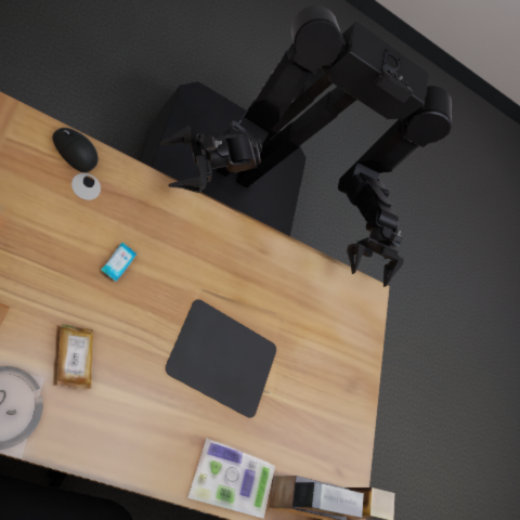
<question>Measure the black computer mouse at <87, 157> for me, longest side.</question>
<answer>0.4ft</answer>
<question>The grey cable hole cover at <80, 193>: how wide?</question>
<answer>0.2ft</answer>
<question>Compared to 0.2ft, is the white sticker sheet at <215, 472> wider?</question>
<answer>yes</answer>
